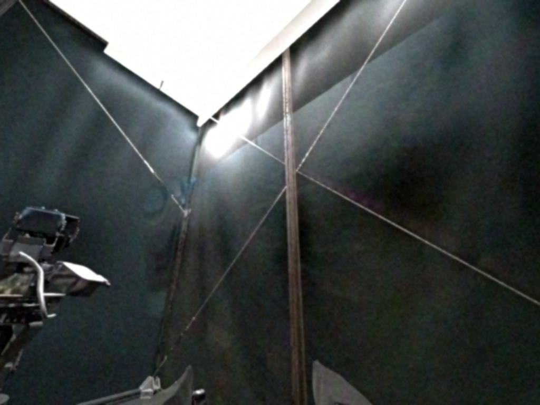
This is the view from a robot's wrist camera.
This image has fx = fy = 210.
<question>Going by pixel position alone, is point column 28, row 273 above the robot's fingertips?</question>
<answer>Yes.</answer>
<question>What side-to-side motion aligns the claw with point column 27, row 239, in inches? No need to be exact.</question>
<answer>14 in left.</answer>
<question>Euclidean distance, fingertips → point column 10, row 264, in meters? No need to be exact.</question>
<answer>0.43 m.</answer>
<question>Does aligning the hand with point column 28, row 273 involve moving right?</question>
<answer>No.</answer>
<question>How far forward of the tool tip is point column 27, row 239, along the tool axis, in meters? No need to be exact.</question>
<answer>0.21 m.</answer>
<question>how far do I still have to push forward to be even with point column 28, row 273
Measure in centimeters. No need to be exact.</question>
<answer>21 cm.</answer>
